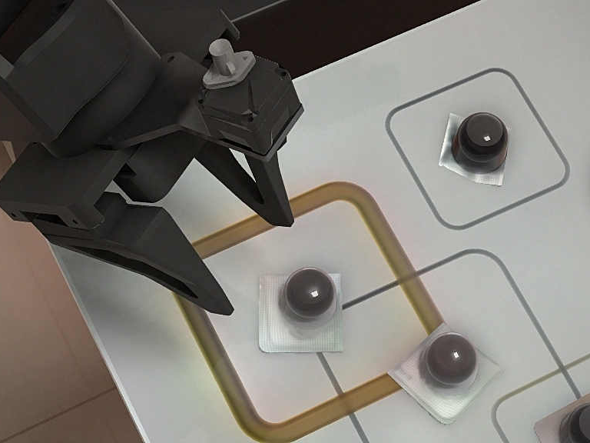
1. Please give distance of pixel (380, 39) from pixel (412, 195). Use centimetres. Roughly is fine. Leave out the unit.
37
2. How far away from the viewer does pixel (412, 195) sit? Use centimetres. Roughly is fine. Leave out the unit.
75
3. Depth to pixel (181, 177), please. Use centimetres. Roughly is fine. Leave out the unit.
75
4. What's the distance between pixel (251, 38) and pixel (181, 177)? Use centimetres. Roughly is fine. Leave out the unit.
28
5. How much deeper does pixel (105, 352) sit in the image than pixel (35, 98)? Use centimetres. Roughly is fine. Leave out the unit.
15
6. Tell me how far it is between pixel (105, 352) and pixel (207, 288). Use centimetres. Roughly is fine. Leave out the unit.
10
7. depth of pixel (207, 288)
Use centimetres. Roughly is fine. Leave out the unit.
63
